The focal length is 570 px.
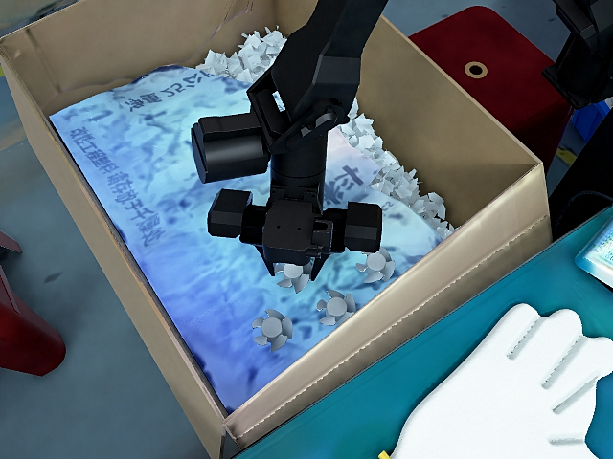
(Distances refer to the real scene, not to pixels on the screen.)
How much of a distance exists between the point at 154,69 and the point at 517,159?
53.5 centimetres

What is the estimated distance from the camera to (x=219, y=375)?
651 mm

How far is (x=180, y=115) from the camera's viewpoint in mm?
811

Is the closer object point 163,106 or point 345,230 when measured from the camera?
point 345,230

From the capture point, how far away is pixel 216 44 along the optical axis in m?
0.887

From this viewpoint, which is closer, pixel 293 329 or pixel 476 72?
pixel 293 329

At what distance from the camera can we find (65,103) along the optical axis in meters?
0.787

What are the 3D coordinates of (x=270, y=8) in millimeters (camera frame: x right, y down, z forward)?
(-57, -352, 905)

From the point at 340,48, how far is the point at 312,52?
2.3cm

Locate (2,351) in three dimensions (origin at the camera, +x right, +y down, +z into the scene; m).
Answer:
(-0.583, 0.234, 1.091)

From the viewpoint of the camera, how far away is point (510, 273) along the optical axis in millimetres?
537

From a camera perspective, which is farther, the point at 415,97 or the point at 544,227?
the point at 415,97

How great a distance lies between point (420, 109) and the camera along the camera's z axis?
2.323 ft

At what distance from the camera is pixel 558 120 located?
3.467 feet

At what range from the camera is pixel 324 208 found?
2.395 feet

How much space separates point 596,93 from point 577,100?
0.066 feet

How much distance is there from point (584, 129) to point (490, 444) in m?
1.290
